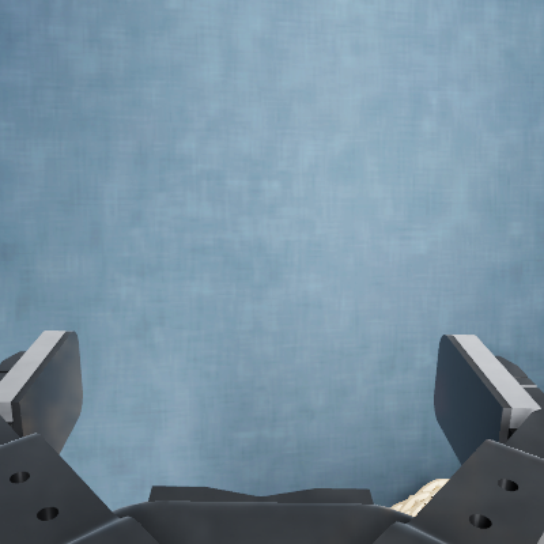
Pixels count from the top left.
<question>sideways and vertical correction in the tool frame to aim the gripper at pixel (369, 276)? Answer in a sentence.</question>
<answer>The alignment correction needed for pixel (369, 276) in the tool frame is 52 millimetres right and 18 millimetres down.</answer>
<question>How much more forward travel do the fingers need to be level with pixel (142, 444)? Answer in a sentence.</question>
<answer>It's 92 millimetres.</answer>
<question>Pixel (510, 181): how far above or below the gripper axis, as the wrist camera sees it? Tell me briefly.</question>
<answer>22 millimetres up in the wrist view.</answer>
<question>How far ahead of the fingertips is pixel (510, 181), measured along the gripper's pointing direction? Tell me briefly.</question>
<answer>Pixel (510, 181): 155 millimetres.</answer>
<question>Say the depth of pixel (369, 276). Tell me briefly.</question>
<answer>Roughly 282 millimetres from the viewpoint.</answer>
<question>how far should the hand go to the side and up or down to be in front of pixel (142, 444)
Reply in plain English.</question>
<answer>49 millimetres left and 83 millimetres down to line up with pixel (142, 444).</answer>
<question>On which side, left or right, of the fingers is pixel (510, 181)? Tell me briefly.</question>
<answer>From what I can see, right.</answer>
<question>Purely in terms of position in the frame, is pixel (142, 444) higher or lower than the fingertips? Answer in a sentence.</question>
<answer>In the frame, pixel (142, 444) appears lower than the fingertips.</answer>
